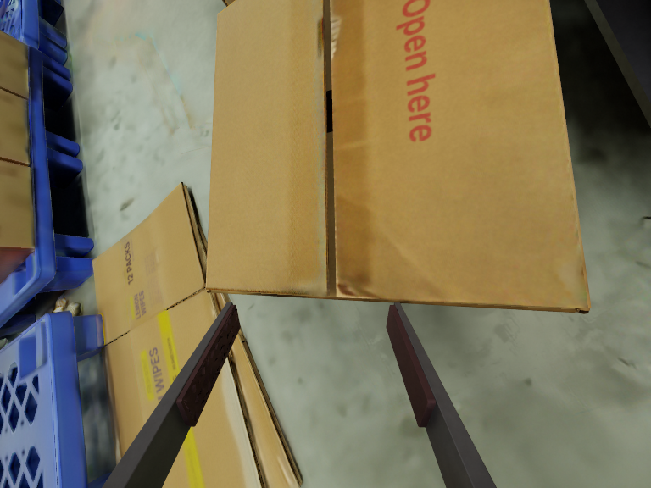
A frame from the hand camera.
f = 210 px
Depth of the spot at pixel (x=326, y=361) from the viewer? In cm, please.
39.0 centimeters.
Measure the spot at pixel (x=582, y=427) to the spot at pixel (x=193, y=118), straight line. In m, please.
0.970 meters.
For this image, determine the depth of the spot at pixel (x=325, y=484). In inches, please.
14.6 inches.
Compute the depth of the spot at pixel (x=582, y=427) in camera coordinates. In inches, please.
10.2 inches.
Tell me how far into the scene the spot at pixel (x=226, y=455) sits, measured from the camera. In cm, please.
41.8 centimeters.
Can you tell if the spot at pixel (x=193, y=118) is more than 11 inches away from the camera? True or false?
True.
